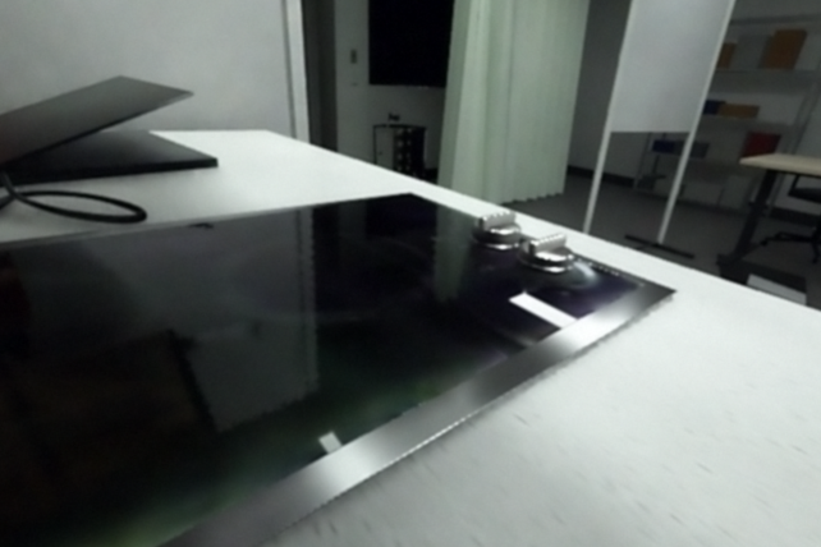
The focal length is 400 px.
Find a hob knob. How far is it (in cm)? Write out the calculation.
Position in the image: (545, 260)
Edges: (516, 254), (574, 254)
Apparent size = 574 − 516 = 58 px
True size ≈ 4.2 cm
Distance = focal length × true size / apparent size = 400 × 4.2 / 58 = 29.0 cm
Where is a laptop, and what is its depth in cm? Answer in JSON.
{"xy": [65, 127], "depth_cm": 48.4}
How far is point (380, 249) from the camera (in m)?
0.317
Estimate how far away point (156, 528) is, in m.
0.114
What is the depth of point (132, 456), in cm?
13.4
